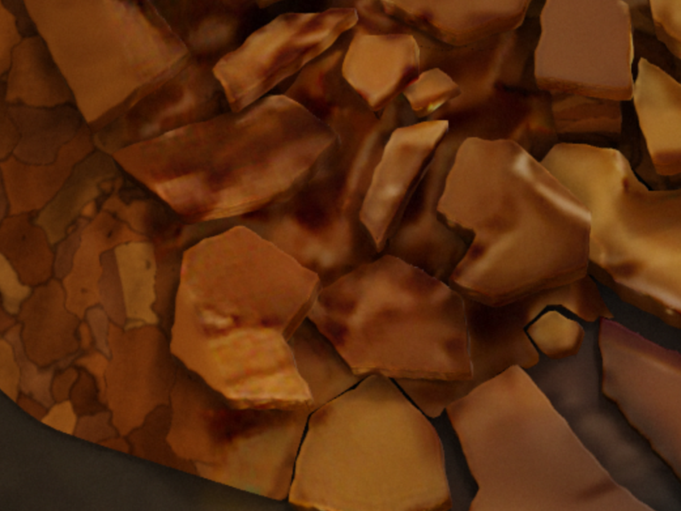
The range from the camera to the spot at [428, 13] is 28.5 inches.
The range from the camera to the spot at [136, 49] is 29.0 inches.
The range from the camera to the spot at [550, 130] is 29.2 inches.
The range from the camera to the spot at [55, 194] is 29.3 inches.
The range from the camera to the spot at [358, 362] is 27.9 inches.
